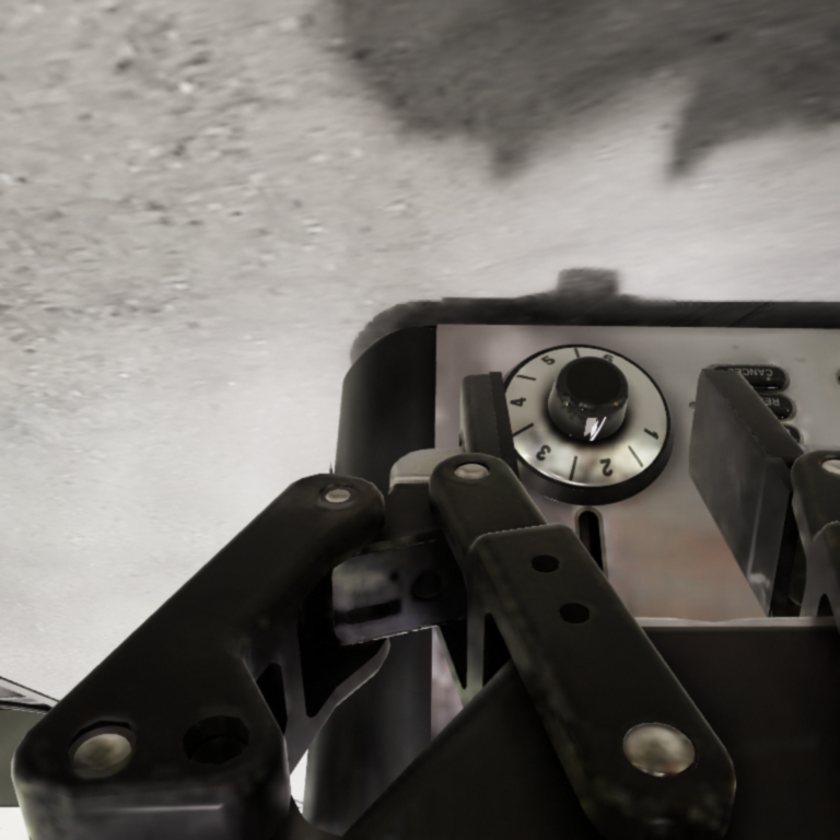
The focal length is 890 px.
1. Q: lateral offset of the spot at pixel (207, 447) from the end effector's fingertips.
left by 12.4 centimeters
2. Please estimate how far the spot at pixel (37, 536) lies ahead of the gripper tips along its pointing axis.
22.9 centimeters
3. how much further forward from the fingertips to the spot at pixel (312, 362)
14.0 centimeters
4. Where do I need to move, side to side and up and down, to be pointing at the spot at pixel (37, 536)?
left by 23.2 centimeters and down by 17.6 centimeters
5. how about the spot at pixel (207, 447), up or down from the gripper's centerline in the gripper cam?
down
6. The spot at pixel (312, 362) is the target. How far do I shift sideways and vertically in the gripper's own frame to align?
left by 7.3 centimeters and down by 4.4 centimeters
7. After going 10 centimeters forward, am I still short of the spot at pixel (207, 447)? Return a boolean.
true
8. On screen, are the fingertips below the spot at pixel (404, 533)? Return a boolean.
false
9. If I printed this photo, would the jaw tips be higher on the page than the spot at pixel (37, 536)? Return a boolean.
true
